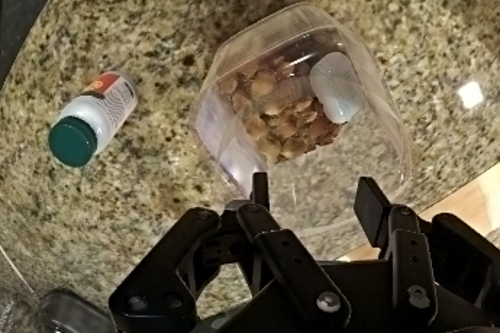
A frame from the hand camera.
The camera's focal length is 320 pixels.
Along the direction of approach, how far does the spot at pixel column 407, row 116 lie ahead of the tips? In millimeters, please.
158 mm or so.

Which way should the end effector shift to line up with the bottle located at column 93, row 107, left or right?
From what I can see, left.

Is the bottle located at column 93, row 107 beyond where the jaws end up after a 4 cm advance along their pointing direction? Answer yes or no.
Yes.

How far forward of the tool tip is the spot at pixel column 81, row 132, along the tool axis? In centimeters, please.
Approximately 4.8 cm.

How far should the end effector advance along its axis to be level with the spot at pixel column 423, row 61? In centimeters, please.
14.2 cm forward.

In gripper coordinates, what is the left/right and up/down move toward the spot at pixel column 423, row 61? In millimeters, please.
The gripper should go 135 mm to the right and 71 mm up.

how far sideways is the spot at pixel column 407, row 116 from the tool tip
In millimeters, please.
It comes to 131 mm to the right.

